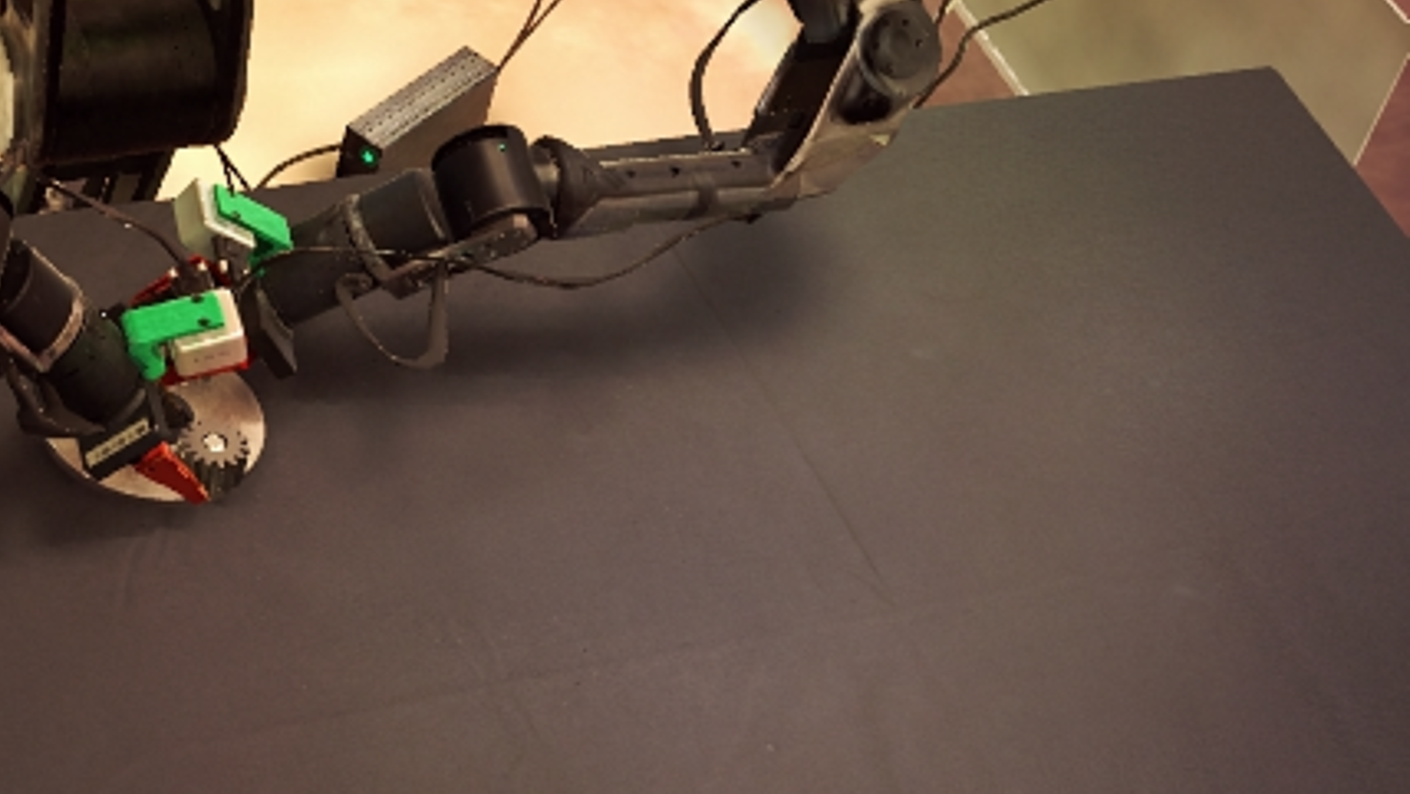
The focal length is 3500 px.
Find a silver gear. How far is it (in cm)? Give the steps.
Location: (228, 476)
Opposite edges: (192, 422), (240, 478)
Apparent span = √((240 − 192)² + (478 − 422)²) = 74 px
Real span ≈ 4.4 cm
Distance = focal length × real span ÷ apparent span = 3500 × 4.4 ÷ 74 = 208.1 cm
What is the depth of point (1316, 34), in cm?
297.7
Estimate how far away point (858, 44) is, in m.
2.178
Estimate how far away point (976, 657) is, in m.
2.149
